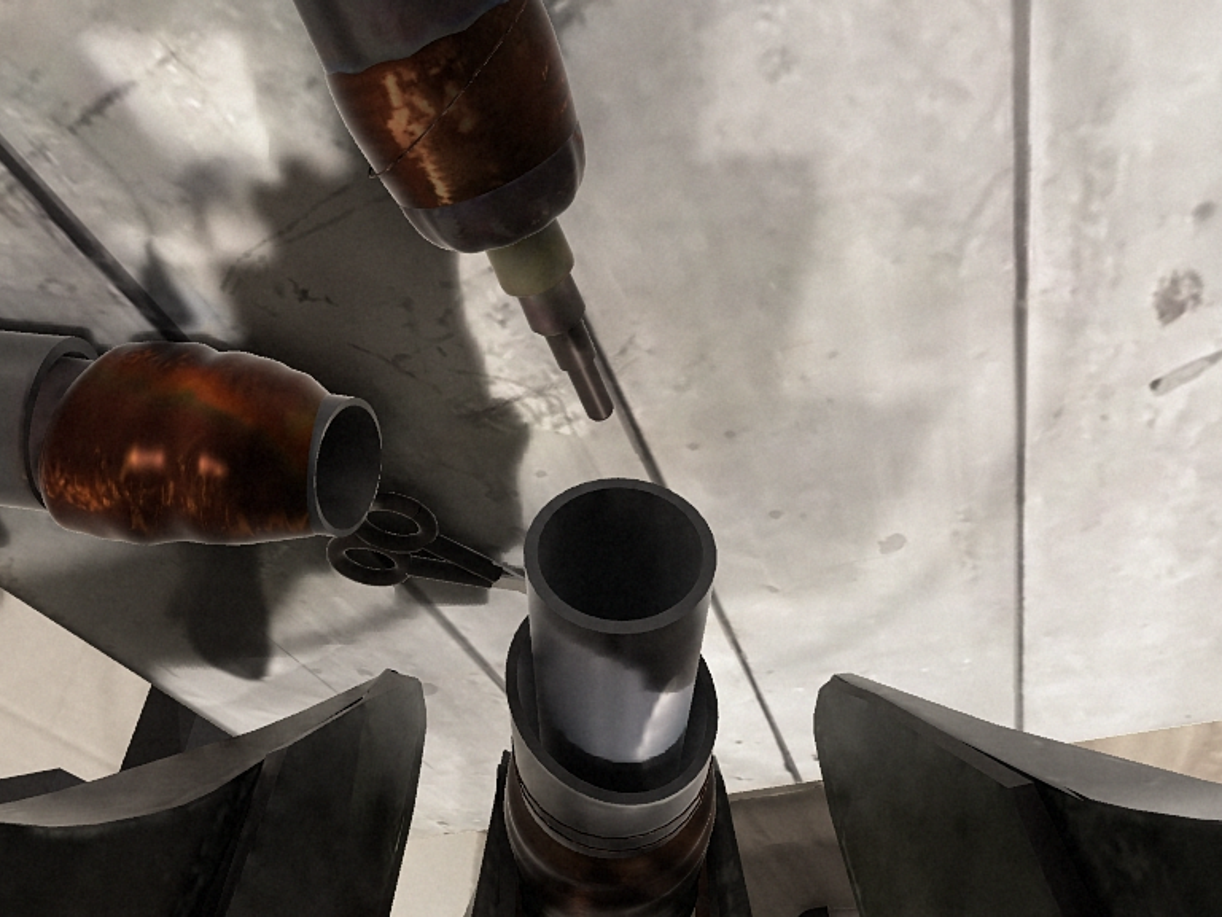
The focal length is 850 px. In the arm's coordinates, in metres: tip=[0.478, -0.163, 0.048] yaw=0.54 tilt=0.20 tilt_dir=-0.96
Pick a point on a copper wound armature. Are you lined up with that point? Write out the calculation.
Copper wound armature: pixel (436, 77)
Going straight down, the gripper lands at: (612, 606)
Offset right in the picture ~ -0.024 m
Offset up in the picture ~ 0.063 m
Picture right, in the arm's axes = (cos(yaw), sin(yaw)) = (cos(0.54), sin(0.54)) = (0.858, 0.514)
Picture up, in the arm's axes = (-sin(yaw), cos(yaw)) = (-0.514, 0.858)
Move = offset right * picture right + offset up * picture up = -0.024 * (0.858, 0.514) + 0.063 * (-0.514, 0.858) = (-0.053, 0.042) m
New position = tip + move = (0.478, -0.163) + (-0.053, 0.042) = (0.425, -0.121) m
Length of the move = sqrt((-0.053)**2 + 0.042**2) = 0.068 m
Lined up (within 0.02 m)? 0.068 >= 0.02, so no
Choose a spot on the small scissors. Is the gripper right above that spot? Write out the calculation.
Small scissors: pixel (467, 564)
Going straight down, the gripper lands at: (612, 606)
Offset right in the picture ~ -0.039 m
Offset up in the picture ~ -0.090 m, after correcting for the viewing angle (in raw pixels, the point is above the landing spot)
Picture right, in the arm's axes = (cos(yaw), sin(yaw)) = (cos(0.54), sin(0.54)) = (0.858, 0.514)
Picture up, in the arm's axes = (-sin(yaw), cos(yaw)) = (-0.514, 0.858)
Move = offset right * picture right + offset up * picture up = -0.039 * (0.858, 0.514) + (-0.090) * (-0.514, 0.858) = (0.013, -0.097) m
New position = tip + move = (0.478, -0.163) + (0.013, -0.097) = (0.491, -0.260) m
Length of the move = sqrt(0.013**2 + (-0.097)**2) = 0.098 m
Lined up (within 0.02 m)? 0.098 >= 0.02, so no
